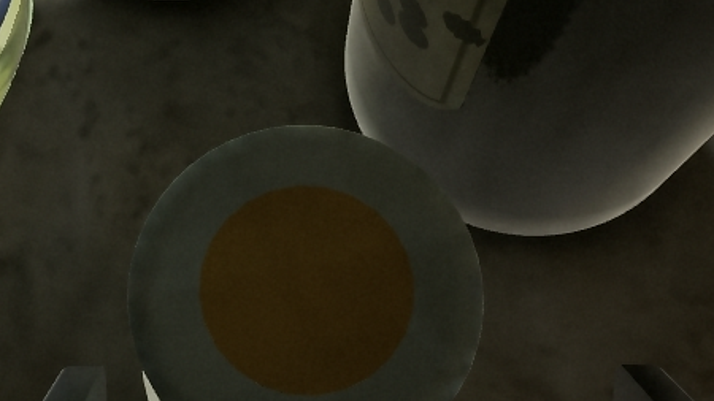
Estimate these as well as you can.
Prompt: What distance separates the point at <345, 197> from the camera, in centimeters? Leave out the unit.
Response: 13.6

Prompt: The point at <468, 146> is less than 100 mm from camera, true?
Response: no

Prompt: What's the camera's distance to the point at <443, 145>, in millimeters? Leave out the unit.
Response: 222

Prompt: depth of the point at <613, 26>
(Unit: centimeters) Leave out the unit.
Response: 16.0

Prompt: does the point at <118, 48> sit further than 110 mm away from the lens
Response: yes

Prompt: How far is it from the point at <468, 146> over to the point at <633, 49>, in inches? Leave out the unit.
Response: 2.2

